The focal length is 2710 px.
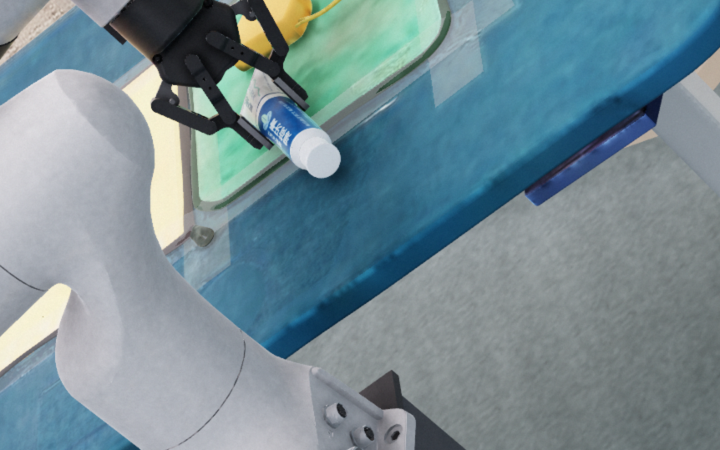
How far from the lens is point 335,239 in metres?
2.173

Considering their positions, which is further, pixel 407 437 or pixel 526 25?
pixel 526 25

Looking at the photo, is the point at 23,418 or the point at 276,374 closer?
the point at 276,374

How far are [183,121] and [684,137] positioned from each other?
493 millimetres

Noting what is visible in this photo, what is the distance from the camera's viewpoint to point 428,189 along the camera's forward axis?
2124 mm

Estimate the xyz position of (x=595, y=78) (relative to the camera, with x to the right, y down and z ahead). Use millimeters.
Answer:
(179, -111, 2058)

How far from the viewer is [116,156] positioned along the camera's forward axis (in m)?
1.758

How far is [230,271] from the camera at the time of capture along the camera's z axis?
2.254 m

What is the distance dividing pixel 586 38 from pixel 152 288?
46.2 cm

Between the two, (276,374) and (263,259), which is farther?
(263,259)

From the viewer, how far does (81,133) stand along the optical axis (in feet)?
5.740

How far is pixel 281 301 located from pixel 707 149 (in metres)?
0.524

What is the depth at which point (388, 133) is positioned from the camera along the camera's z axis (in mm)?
2215

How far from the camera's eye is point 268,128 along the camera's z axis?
228.1cm

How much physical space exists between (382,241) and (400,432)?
0.229m

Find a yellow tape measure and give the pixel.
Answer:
(283, 9)

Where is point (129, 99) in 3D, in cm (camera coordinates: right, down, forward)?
(-15.2, -8.3, 179.2)

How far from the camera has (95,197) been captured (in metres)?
1.762
